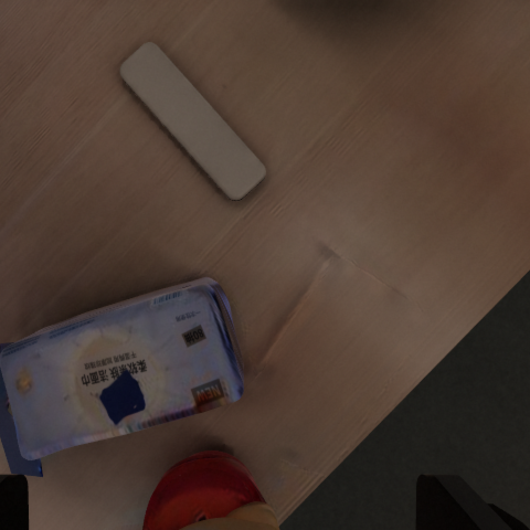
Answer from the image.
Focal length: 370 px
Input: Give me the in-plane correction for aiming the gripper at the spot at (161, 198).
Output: Left 3.0 inches, up 4.3 inches.
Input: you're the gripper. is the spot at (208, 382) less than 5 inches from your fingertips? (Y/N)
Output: N.
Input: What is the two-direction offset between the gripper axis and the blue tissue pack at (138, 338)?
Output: Left 3.1 inches, down 0.5 inches.
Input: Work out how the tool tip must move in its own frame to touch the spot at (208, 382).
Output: Left 0.9 inches, down 1.9 inches, forward 8.3 inches.
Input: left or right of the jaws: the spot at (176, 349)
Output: Left.
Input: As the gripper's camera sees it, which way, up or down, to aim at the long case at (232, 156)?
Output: Up.
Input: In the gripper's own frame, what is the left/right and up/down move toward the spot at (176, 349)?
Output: Left 1.9 inches, down 0.9 inches.
